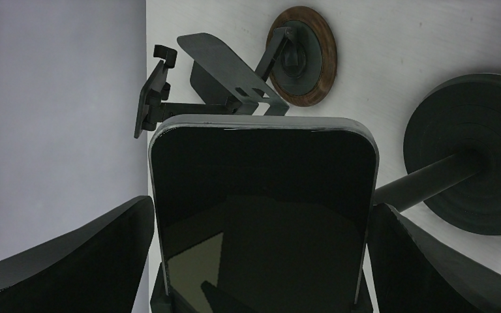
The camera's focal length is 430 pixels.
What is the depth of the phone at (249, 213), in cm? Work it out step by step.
Real size ≈ 7.1 cm
Edges: (155, 213), (371, 213)
Size in the image = 371 − 155 = 216 px
Depth = focal length × real size ÷ size in the image = 430 × 7.1 ÷ 216 = 14.1 cm
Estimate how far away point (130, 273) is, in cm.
13.3
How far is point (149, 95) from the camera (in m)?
0.452
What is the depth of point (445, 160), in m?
0.271
